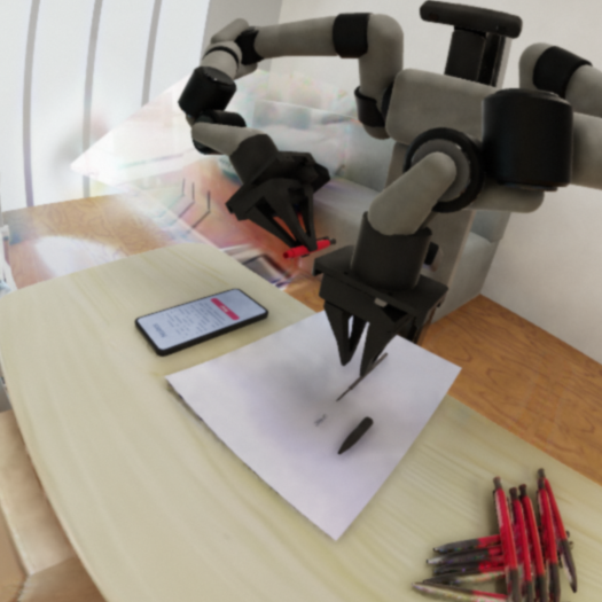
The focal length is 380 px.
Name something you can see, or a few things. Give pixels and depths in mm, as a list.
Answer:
- black phone (216,315): 462 mm

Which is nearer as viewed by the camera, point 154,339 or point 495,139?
point 495,139

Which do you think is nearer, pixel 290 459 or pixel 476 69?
pixel 290 459

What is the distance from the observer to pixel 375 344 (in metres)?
0.301

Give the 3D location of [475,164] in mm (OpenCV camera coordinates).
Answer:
(110, -86, 213)

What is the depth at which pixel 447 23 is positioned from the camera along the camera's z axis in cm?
49.0

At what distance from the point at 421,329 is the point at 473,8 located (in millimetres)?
679

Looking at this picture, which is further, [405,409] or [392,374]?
[392,374]

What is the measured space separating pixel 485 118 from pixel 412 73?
16.17 inches

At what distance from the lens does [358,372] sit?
0.423 meters

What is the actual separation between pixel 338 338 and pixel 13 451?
14.89 inches

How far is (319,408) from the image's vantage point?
366mm

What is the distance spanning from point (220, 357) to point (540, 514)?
1.174ft

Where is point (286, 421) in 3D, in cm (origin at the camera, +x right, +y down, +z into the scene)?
(-1.4, 11.3, 34.5)

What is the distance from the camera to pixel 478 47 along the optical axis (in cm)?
48.4

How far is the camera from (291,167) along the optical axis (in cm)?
41.6

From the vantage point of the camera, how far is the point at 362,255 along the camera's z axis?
284 millimetres

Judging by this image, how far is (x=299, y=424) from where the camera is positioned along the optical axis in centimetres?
34.4
